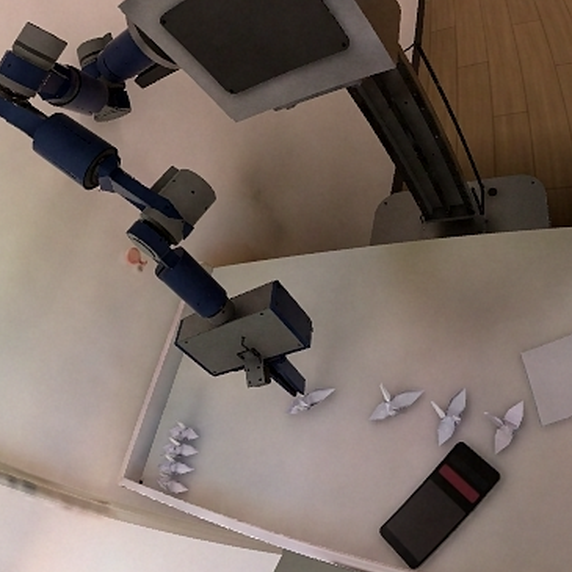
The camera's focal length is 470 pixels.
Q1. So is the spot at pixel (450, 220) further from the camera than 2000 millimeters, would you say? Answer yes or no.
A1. No

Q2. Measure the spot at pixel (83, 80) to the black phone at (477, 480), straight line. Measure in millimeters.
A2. 751

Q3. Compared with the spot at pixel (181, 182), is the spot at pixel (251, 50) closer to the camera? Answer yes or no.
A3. No

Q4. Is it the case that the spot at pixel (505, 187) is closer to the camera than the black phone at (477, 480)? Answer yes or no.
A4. No

